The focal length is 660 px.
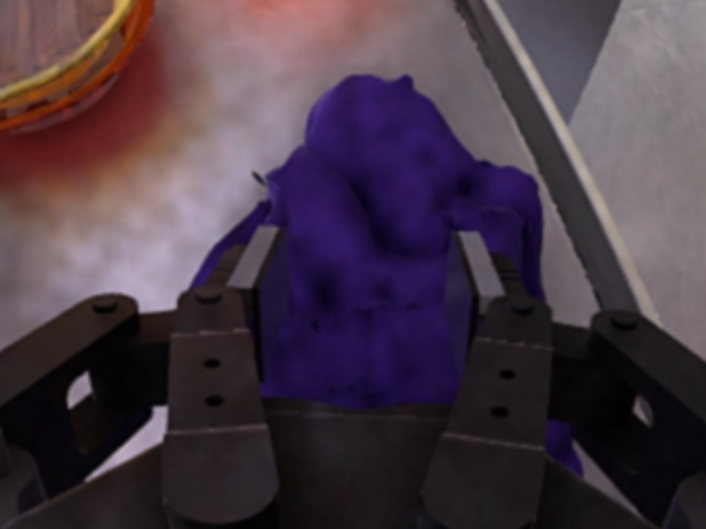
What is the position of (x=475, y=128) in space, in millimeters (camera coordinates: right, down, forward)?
(51, -56, 265)

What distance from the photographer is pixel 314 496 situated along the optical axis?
7.5cm

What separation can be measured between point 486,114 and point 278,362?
14.1 centimetres

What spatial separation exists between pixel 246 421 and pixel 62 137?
234 millimetres

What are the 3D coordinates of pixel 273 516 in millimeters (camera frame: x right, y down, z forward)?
(-8, 26, 63)

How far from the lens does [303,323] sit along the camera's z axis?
199 millimetres

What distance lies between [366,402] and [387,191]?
0.229 feet

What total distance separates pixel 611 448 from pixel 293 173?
14.2 cm

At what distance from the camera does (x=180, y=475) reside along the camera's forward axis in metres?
0.065

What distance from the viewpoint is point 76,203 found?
25.5 centimetres

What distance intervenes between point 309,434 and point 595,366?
5.4 cm

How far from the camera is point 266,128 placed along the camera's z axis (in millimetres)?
267

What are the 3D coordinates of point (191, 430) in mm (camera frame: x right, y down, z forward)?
(-19, 20, 75)

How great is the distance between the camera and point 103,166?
261 mm

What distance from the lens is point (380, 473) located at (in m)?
0.078

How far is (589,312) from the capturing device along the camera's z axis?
23.5 centimetres

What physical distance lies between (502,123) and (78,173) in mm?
182

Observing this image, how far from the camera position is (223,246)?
215 mm

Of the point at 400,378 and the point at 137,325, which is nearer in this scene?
the point at 137,325
